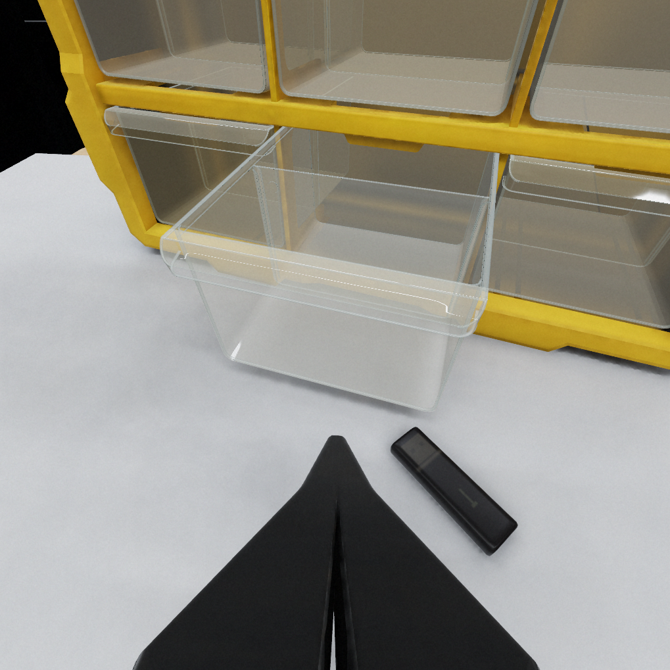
Question: How far does the camera sit from point (248, 466)?
A) 0.18 metres B) 0.35 metres
Answer: A

Question: How far does the camera sit from point (294, 509)?
A) 0.07 metres B) 0.29 metres C) 0.14 metres D) 0.03 metres
Answer: A

Question: How far does the camera sit from point (375, 655)?
A) 0.02 metres B) 0.04 metres
Answer: B

Question: How far does the camera sit from point (56, 482)?
A) 0.35 metres B) 0.12 metres C) 0.17 metres D) 0.24 metres
Answer: C

Question: How far does the camera sit from the black usb flash drive at (425, 457)?
A) 0.17 metres B) 0.30 metres
Answer: A

Question: How far does the camera sit from point (216, 460)?
A) 0.85 metres B) 0.39 metres C) 0.08 metres D) 0.18 metres
Answer: D

Question: How long would a straight line from point (492, 425) to point (375, 655) be?
A) 0.17 metres B) 0.26 metres
Answer: A

Question: Estimate depth: point (492, 425).
A) 0.59 metres B) 0.41 metres C) 0.28 metres D) 0.19 metres
Answer: D

